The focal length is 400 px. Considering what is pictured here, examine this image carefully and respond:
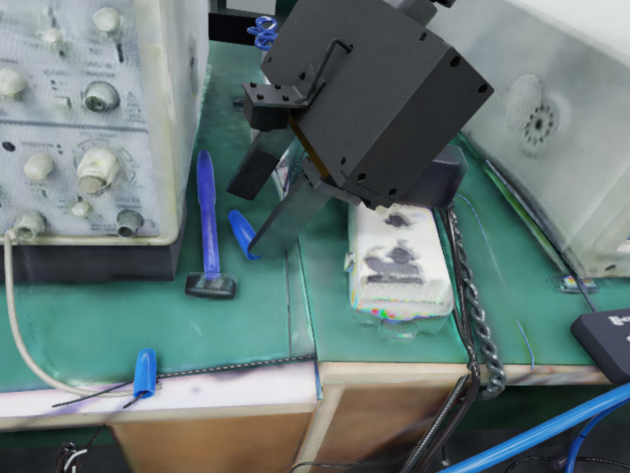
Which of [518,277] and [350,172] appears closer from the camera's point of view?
[350,172]

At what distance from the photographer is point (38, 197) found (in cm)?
21.6

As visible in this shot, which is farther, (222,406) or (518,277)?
(518,277)

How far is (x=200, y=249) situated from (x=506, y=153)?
29.8cm

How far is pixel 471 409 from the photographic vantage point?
1.419ft

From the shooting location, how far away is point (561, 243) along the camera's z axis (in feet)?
1.057

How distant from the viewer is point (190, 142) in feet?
1.016

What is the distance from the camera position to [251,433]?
269mm

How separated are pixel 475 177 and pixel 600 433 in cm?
31.3

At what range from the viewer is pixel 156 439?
0.260 meters

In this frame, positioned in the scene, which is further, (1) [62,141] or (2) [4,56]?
(1) [62,141]

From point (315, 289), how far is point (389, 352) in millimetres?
64

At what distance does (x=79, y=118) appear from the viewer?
0.197 metres

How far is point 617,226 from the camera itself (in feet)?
0.901

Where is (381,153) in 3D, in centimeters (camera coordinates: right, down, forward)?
(3.4, -4.2, 20.4)

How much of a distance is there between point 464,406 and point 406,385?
3.9cm

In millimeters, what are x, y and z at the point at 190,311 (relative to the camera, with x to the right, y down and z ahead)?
(-82, 49, 263)
